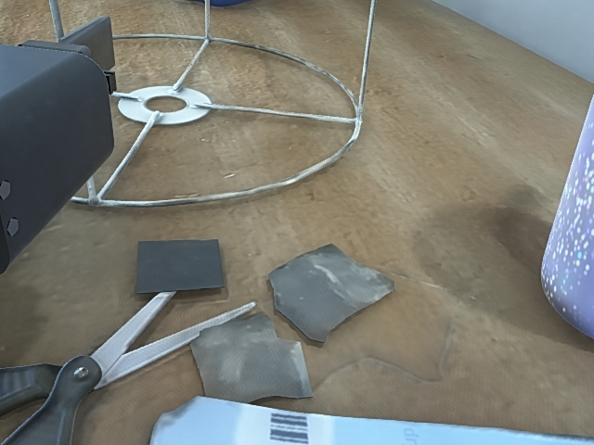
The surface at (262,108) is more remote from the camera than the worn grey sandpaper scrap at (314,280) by 19.0 centimeters.
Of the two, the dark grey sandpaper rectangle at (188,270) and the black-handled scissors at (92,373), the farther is the dark grey sandpaper rectangle.
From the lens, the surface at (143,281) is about 32.4 centimeters away.
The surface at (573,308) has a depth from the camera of 31.3 centimeters.
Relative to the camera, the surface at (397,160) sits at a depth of 46.3 centimeters.
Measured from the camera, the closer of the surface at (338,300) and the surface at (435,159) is the surface at (338,300).
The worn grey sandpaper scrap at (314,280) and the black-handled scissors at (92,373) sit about 12.1 centimeters from each other.
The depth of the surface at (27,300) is 31.4 centimeters.
